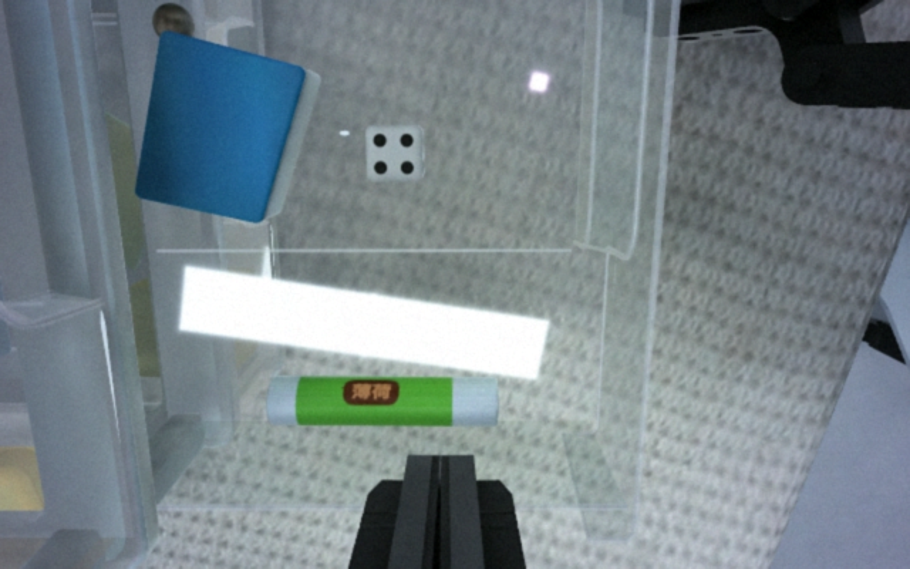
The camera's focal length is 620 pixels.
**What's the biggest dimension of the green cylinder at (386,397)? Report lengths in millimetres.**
Roughly 50 mm.

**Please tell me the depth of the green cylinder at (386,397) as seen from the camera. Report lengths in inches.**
Roughly 7.5 in.

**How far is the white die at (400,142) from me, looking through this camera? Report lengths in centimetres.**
Roughly 17.1 cm.

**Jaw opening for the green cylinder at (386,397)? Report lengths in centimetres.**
Roughly 1.5 cm.

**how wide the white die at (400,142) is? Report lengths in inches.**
Roughly 0.6 in.

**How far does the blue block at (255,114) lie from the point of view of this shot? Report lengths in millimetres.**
Roughly 163 mm.

